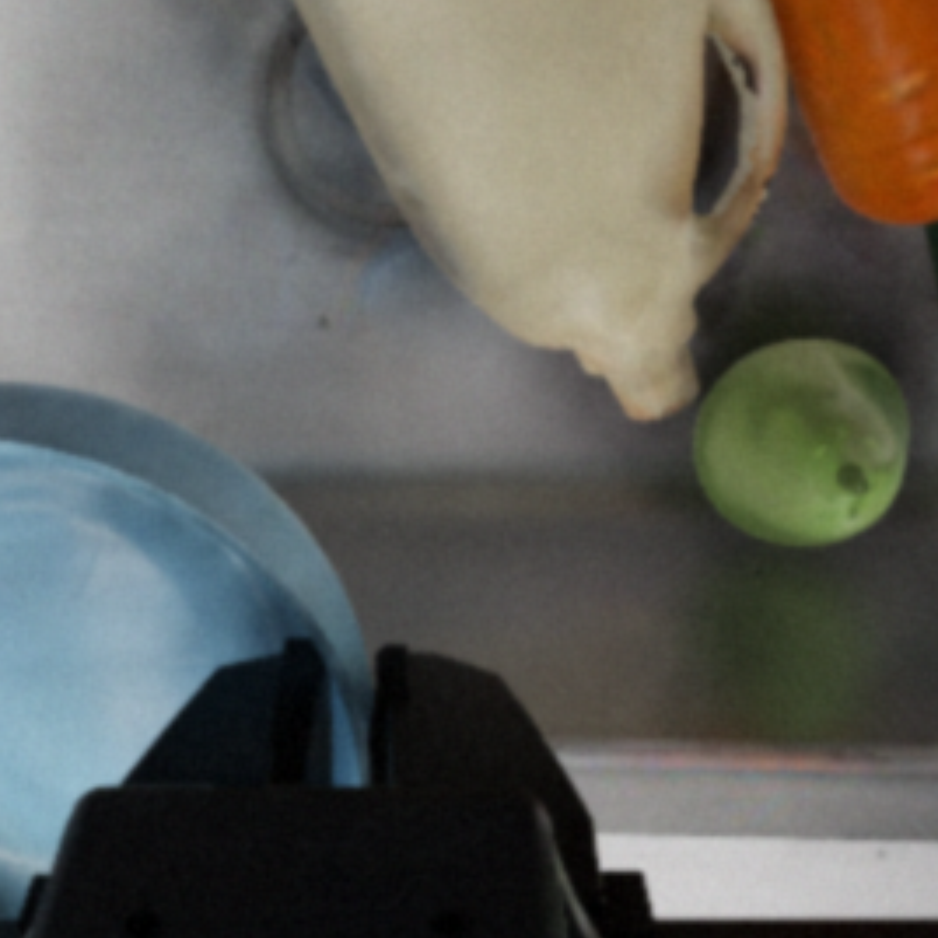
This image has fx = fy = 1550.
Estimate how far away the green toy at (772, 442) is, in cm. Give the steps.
Actual size ≈ 3.3 cm
Edges: (693, 442), (906, 442)
Size in pixels = 906 - 693 = 213 px
Distance = focal length · actual size / size in pixels = 1550 · 3.3 / 213 = 24.0 cm
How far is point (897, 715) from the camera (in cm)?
23.0
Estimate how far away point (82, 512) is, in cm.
16.5
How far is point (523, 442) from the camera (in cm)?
27.6
